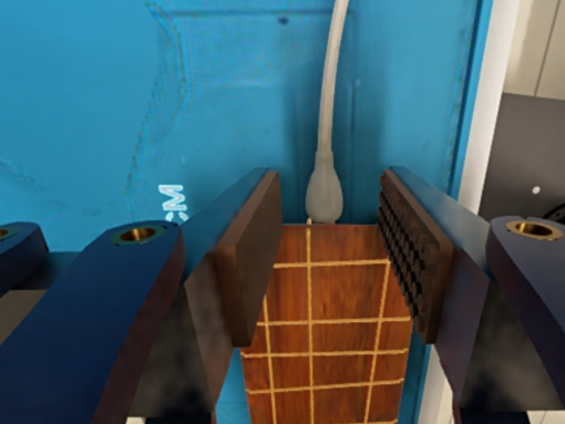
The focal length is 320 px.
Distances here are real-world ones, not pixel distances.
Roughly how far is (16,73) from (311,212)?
0.354ft

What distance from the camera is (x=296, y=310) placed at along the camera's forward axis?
0.433ft

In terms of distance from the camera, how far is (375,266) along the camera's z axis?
12.1cm

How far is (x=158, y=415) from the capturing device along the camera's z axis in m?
0.046

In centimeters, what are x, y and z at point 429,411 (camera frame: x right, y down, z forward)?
(8.4, 11.3, 16.1)

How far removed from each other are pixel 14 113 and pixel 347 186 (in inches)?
4.70

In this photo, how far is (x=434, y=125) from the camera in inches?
4.44

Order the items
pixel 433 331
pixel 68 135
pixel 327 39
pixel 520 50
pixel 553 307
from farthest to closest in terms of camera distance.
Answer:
pixel 520 50
pixel 68 135
pixel 327 39
pixel 433 331
pixel 553 307

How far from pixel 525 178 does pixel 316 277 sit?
579 millimetres

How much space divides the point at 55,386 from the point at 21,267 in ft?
0.091

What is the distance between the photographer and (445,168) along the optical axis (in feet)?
0.383

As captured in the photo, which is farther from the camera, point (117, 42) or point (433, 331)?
point (117, 42)

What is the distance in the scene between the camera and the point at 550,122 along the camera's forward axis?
1.610ft

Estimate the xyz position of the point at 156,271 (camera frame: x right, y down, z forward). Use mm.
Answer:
(-12, 6, 33)

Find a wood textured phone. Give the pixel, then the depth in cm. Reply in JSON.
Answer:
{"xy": [367, 282], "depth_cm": 12.4}

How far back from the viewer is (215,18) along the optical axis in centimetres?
11.3

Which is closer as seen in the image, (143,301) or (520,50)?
(143,301)

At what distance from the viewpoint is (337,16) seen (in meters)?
0.102

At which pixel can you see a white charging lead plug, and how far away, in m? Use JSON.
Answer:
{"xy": [329, 193], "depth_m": 0.115}
